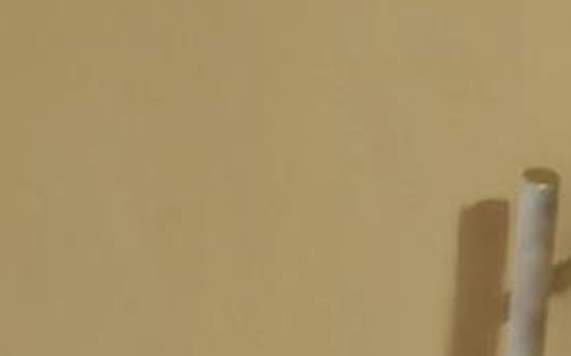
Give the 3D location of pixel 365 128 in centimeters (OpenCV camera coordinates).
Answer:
(2.5, -1.6, 149.0)

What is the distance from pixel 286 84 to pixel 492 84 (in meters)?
0.09

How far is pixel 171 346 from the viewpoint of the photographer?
5.190 ft

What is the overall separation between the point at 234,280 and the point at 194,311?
0.080 feet

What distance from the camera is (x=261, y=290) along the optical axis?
1.54 metres

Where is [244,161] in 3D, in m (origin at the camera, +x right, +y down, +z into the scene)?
(-0.013, -0.005, 1.533)

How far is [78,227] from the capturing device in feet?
5.25

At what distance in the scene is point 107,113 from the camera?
5.167 feet

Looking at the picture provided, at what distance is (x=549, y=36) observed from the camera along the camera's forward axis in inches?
56.07

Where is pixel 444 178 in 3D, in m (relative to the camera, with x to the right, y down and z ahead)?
(0.049, 0.000, 1.471)

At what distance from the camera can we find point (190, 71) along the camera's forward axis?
1541mm

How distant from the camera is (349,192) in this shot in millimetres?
1503

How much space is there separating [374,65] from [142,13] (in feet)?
0.34

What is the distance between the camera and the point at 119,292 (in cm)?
159.4

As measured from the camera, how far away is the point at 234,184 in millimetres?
1540
